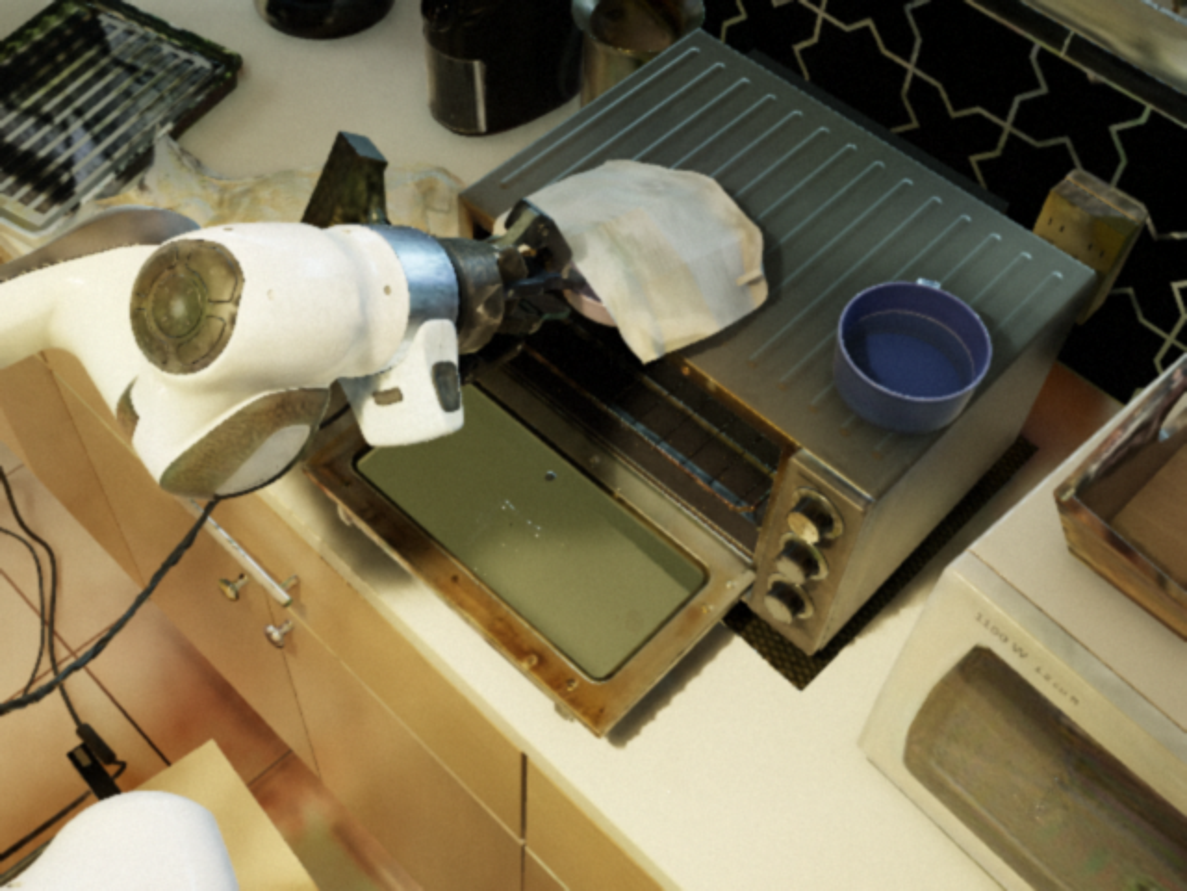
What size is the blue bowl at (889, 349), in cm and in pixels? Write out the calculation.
Physical size ~ 10.8 cm
Edge pixels: (842, 312), (969, 398)
Apparent size = sqrt((969 - 842)**2 + (398 - 312)**2) = 153 px
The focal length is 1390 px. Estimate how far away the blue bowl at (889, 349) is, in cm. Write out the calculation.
Distance from the camera = focal length * physical size / apparent size = 1390 * 10.8 / 153 = 98.1 cm
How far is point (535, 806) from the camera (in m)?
1.216
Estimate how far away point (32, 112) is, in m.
1.473
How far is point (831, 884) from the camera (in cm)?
106.0
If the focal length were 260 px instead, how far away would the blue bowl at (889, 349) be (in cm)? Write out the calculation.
Distance from the camera = focal length * physical size / apparent size = 260 * 10.8 / 153 = 18.4 cm
